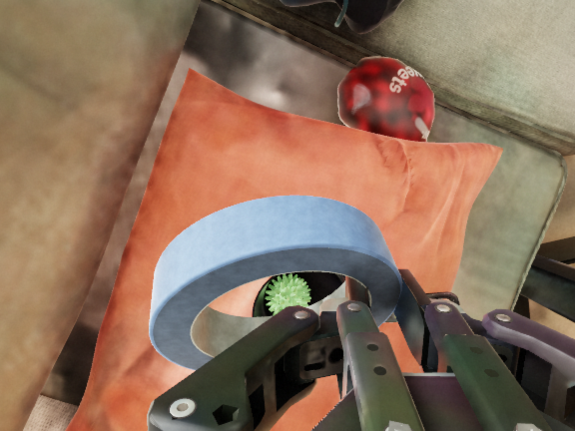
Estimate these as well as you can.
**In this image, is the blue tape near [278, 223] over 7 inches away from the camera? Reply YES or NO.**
NO

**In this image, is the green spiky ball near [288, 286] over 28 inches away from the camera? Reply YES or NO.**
NO

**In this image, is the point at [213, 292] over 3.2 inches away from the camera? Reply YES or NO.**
YES

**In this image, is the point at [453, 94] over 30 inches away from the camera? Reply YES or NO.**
NO

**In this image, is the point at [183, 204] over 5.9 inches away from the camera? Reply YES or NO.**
YES

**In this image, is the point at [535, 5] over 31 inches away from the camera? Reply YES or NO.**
NO

